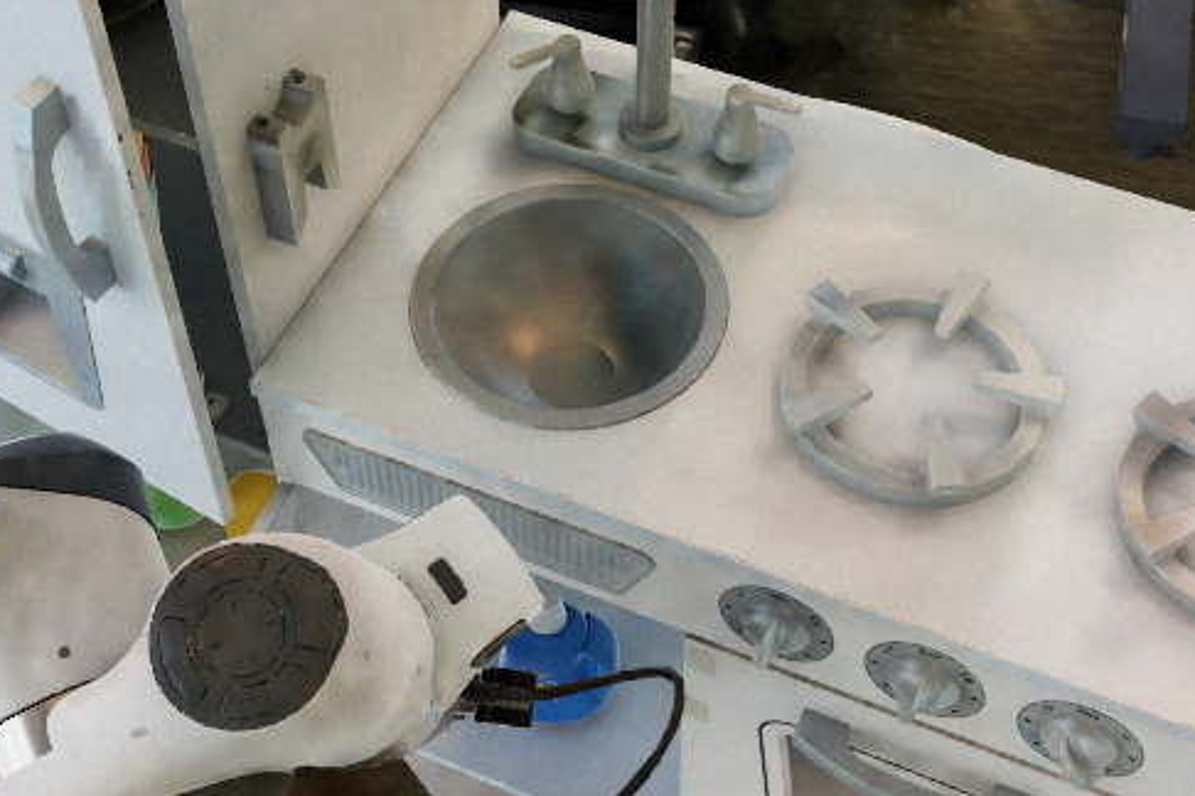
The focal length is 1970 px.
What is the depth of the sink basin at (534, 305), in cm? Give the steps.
Actual size: about 16.6 cm
Edge pixels: (408, 308), (729, 308)
Apparent size = 729 - 408 = 321 px
Distance from the camera = focal length * actual size / apparent size = 1970 * 16.6 / 321 = 101.9 cm
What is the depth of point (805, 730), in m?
0.984
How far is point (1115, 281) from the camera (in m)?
1.027
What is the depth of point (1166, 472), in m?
0.947
